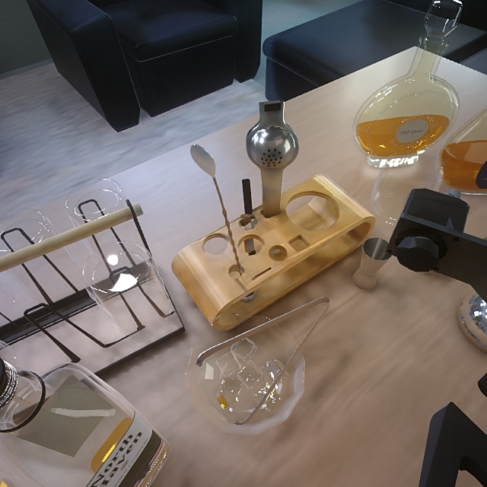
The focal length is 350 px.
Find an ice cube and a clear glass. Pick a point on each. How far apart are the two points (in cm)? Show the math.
Ice cube: at (245, 345), depth ≈ 40.8 cm
Clear glass: at (121, 294), depth ≈ 30.4 cm
Gap across the image ≈ 13.2 cm
Depth gap = 40.8 - 30.4 = 10.4 cm
Total distance = √(gap across the image² + depth gap²) = √(13.2² + 10.4²) = 16.8 cm
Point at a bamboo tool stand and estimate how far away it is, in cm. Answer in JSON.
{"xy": [202, 271], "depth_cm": 42.8}
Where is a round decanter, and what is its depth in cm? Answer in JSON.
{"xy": [426, 97], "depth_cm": 54.1}
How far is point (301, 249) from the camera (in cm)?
52.1
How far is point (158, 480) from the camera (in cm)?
35.7
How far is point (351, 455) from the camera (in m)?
0.36
